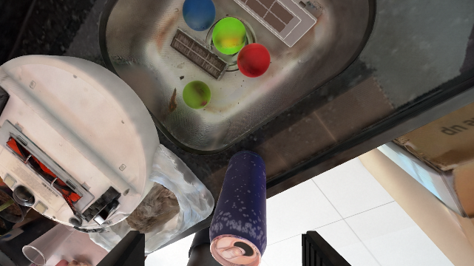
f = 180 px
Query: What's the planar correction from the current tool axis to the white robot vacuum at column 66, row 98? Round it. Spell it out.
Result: Left by twenty-six centimetres, up by ten centimetres
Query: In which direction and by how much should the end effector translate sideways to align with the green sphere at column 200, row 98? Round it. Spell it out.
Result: Left by five centimetres
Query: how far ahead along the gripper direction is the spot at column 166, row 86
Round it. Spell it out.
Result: Thirty-five centimetres
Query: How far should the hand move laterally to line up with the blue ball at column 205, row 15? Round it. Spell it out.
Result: Left by three centimetres
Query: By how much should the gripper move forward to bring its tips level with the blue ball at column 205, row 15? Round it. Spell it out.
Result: Twenty-five centimetres
